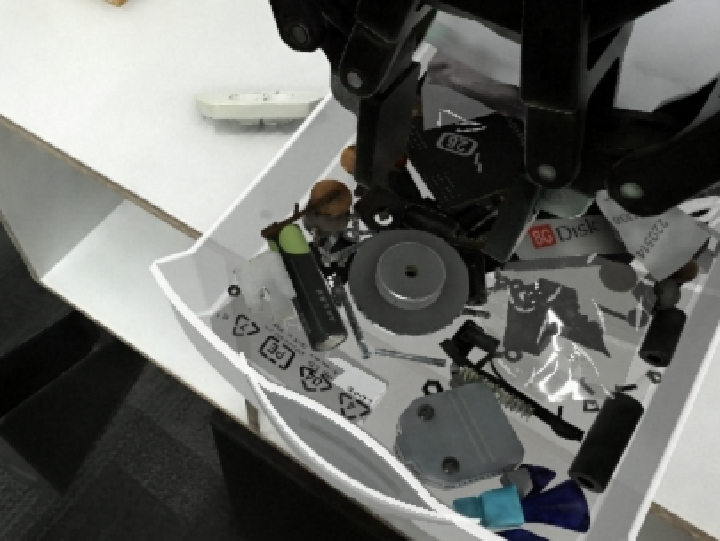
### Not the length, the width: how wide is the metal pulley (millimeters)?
That'd be about 44 millimetres.

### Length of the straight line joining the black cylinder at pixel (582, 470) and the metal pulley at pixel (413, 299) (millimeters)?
They're about 75 millimetres apart.

